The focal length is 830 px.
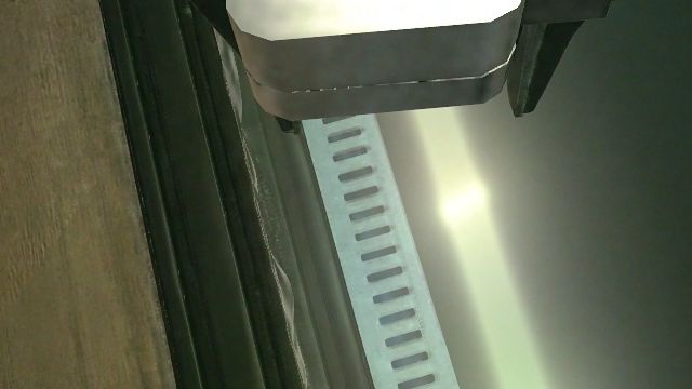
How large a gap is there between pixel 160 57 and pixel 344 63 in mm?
360

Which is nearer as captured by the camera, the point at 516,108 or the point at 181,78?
the point at 516,108

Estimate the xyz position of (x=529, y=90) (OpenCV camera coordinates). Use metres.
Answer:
(0.049, -0.028, 0.221)

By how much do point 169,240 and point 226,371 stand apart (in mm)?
74

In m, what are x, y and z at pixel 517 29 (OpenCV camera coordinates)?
(0.025, -0.024, 0.121)

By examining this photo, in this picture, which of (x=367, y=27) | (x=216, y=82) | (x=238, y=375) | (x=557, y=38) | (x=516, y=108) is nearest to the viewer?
(x=367, y=27)

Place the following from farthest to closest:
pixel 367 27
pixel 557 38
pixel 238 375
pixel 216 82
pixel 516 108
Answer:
pixel 216 82
pixel 238 375
pixel 516 108
pixel 557 38
pixel 367 27

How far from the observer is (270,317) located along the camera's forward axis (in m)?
0.414

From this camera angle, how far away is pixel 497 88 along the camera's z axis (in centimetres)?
13.0

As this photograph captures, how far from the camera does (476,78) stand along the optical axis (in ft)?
0.407

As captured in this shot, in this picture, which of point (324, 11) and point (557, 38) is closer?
point (324, 11)

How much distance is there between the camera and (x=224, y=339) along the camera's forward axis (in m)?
0.412

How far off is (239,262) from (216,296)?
0.023 m

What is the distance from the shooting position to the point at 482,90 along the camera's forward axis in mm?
128

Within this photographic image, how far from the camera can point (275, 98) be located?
5.01 inches

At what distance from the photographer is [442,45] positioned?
11.6cm

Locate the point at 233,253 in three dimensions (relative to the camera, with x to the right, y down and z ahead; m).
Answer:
(-0.058, 0.030, 0.425)

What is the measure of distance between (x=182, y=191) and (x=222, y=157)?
30mm

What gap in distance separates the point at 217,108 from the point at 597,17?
33.9 centimetres

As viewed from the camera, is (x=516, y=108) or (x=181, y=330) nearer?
(x=516, y=108)

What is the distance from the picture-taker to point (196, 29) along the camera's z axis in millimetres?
472

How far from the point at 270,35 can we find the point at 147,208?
33.6 centimetres

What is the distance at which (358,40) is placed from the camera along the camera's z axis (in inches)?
4.47
